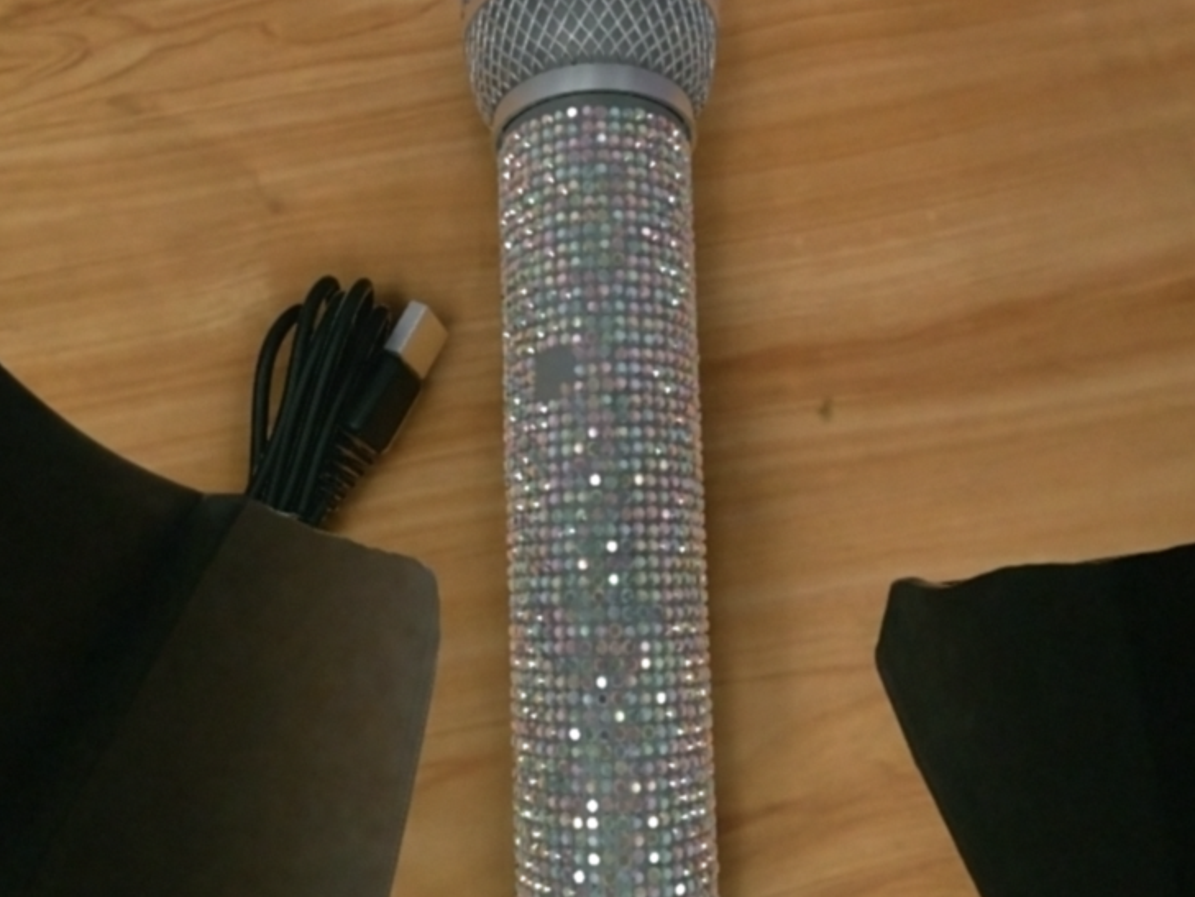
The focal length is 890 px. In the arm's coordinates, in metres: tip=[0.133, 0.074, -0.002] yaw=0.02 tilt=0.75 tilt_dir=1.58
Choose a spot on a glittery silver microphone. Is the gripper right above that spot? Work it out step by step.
Glittery silver microphone: pixel (613, 562)
Spot straight below the gripper: (631, 586)
Error right in the picture ≈ -0.003 m
Error up in the picture ≈ 0.004 m
Picture right, in the arm's axes = (cos(yaw), sin(yaw)) = (cos(0.02), sin(0.02)) = (1.000, 0.020)
Picture up, in the arm's axes = (-sin(yaw), cos(yaw)) = (-0.020, 1.000)
Move = error right × picture right + error up × picture up = -0.003 × (1.000, 0.020) + 0.004 × (-0.020, 1.000) = (-0.003, 0.004) m
Goal = tip + move = (0.133, 0.074) + (-0.003, 0.004) = (0.130, 0.078) m
Distance to move = √((-0.003)² + 0.004²) = 0.005 m
Lined up (within 0.02 m)? 0.005 < 0.02, so yes
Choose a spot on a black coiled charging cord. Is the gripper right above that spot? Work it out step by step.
Black coiled charging cord: pixel (376, 388)
Spot straight below the gripper: (631, 586)
Error right in the picture ≈ -0.048 m
Error up in the picture ≈ 0.041 m
Picture right, in the arm's axes = (cos(yaw), sin(yaw)) = (cos(0.02), sin(0.02)) = (1.000, 0.020)
Picture up, in the arm's axes = (-sin(yaw), cos(yaw)) = (-0.020, 1.000)
Move = error right × picture right + error up × picture up = -0.048 × (1.000, 0.020) + 0.041 × (-0.020, 1.000) = (-0.049, 0.040) m
Goal = tip + move = (0.133, 0.074) + (-0.049, 0.040) = (0.084, 0.114) m
Distance to move = √((-0.049)² + 0.040²) = 0.063 m
Lined up (within 0.02 m)? 0.063 ≥ 0.02, so no
